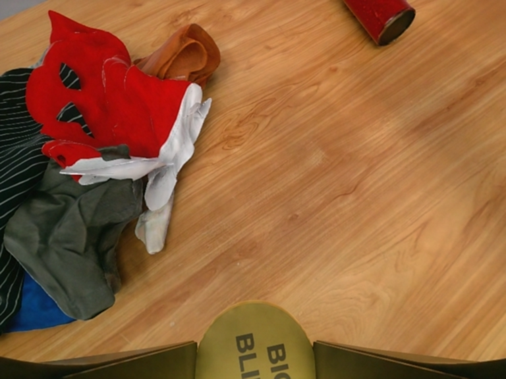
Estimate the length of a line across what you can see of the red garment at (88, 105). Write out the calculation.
Actual size ≈ 16.3 cm
Endpoints: (27, 82), (193, 146)
Size in pixels = √((193 - 27)² + (146 - 82)²) = 178 px
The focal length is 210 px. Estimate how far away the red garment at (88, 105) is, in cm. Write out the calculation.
Depth = focal length × actual size / size in pixels = 210 × 16.3 / 178 = 19.2 cm
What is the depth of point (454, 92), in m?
0.229
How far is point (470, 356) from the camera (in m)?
0.156
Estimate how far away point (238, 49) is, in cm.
25.7
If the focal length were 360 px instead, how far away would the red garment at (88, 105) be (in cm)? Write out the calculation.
Depth = focal length × actual size / size in pixels = 360 × 16.3 / 178 = 33.0 cm
